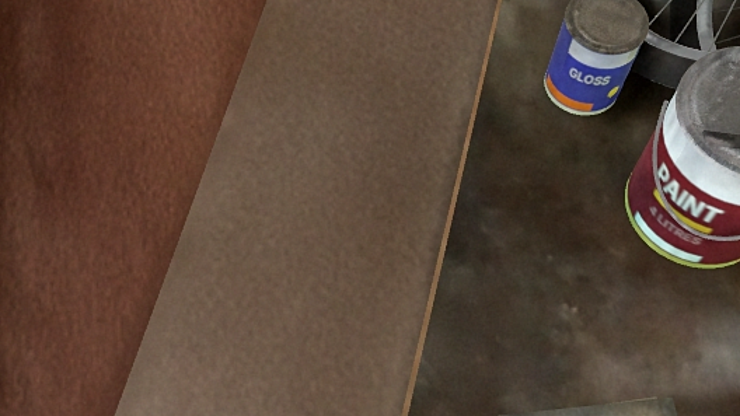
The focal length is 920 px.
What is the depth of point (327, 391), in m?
0.165
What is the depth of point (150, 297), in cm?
19.1
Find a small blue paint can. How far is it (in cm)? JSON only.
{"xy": [572, 88], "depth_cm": 110.2}
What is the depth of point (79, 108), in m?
0.210
